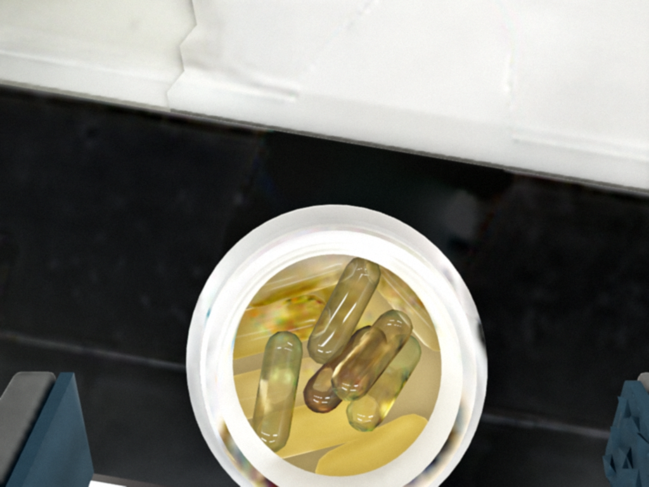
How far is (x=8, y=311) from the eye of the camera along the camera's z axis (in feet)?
0.579

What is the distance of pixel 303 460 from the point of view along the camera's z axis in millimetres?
129

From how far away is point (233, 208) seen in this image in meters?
0.178

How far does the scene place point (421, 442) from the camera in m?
0.112

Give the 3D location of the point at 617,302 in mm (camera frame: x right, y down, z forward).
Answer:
(68, 14, 176)

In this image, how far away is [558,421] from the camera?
0.571 feet

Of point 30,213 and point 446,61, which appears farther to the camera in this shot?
point 446,61

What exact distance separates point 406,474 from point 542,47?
134mm

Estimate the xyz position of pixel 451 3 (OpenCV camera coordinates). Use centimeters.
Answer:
(3.3, -6.3, 20.0)

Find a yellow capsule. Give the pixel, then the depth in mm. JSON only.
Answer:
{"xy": [266, 420], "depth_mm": 118}

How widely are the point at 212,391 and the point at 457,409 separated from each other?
0.032 meters

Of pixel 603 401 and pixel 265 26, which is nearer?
pixel 603 401

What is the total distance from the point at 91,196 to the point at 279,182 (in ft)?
0.145

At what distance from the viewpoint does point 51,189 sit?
0.179 meters

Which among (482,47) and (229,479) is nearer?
(229,479)

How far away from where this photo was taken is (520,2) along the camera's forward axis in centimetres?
20.0

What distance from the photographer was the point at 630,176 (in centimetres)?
19.6
